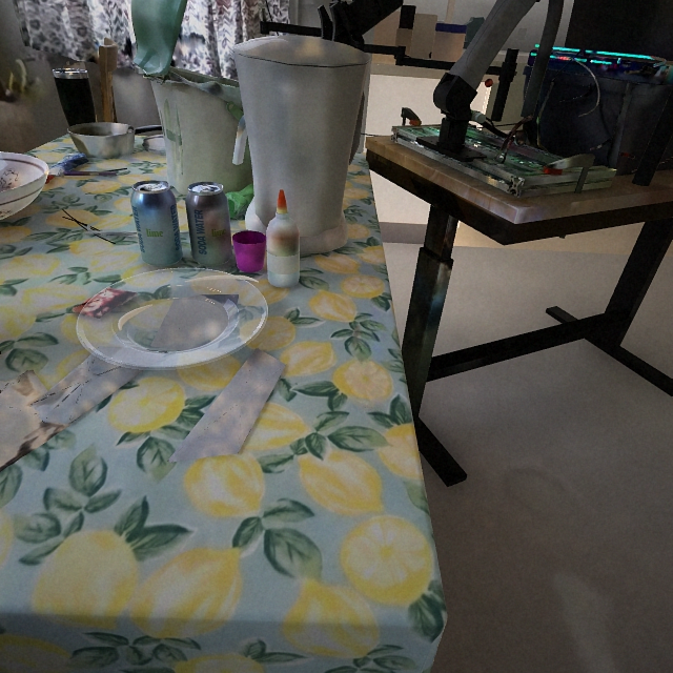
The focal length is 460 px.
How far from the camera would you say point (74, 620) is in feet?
1.075

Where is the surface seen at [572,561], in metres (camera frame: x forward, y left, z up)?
(1.181, -0.606, -0.577)

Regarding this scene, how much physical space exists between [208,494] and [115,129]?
124.6 centimetres

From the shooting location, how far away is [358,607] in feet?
1.111

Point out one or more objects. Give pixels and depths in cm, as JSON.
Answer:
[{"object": "clear round dish", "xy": [180, 313], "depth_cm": 63.1}, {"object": "flat grey strip", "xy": [97, 381], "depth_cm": 50.8}, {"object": "white coffee maker", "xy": [292, 83], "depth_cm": 64.3}]

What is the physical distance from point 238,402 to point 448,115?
2.909 ft

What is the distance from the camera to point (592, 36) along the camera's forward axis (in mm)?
1139

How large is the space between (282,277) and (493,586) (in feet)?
3.063

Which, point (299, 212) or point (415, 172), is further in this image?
point (415, 172)

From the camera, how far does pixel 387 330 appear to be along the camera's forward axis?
2.093ft

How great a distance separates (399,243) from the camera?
2.753 m

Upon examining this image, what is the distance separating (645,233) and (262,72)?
5.385 feet

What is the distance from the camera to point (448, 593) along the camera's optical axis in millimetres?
1094

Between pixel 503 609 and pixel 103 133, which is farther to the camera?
pixel 103 133

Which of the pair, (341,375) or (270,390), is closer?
(270,390)

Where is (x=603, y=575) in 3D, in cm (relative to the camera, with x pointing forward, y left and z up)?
(115.4, -66.9, -60.0)

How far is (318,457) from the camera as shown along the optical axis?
44.9 centimetres

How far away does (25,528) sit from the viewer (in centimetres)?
37.0
